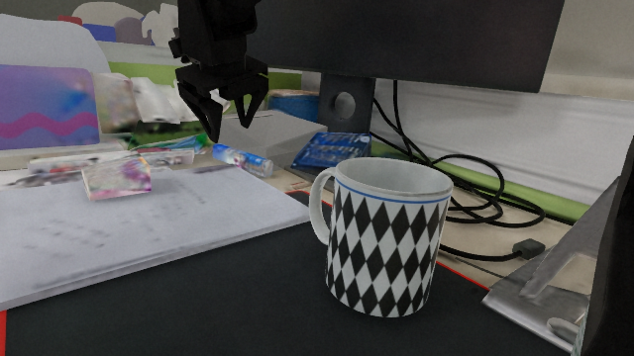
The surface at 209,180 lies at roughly 433 mm from the camera.
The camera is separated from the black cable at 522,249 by 328 mm.
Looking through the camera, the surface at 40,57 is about 470 mm away.
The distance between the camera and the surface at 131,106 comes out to 532 mm.
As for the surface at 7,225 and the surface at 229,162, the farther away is the surface at 229,162.
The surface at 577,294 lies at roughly 271 mm from the camera.
